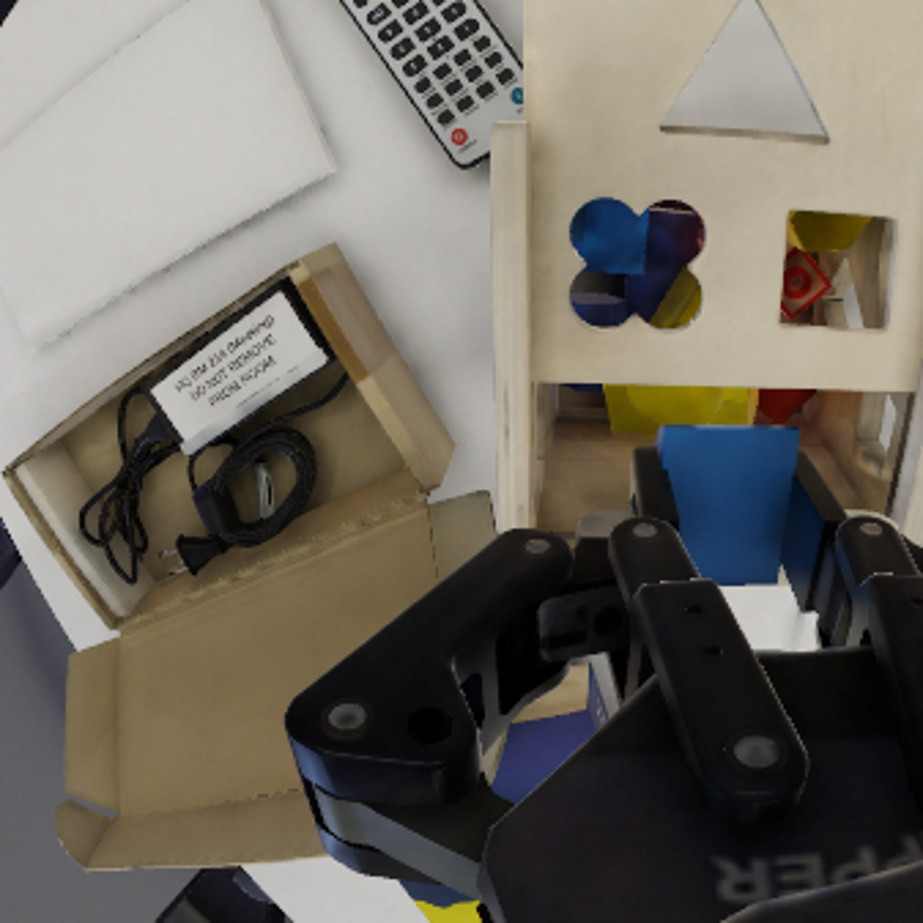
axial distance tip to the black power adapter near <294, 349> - 153 mm
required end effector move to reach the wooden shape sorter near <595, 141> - Left: 29 mm, up: 78 mm, forward: 50 mm
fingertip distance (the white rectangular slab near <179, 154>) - 306 mm
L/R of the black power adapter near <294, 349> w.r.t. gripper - Left
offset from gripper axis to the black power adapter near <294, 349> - Left: 165 mm, down: 11 mm
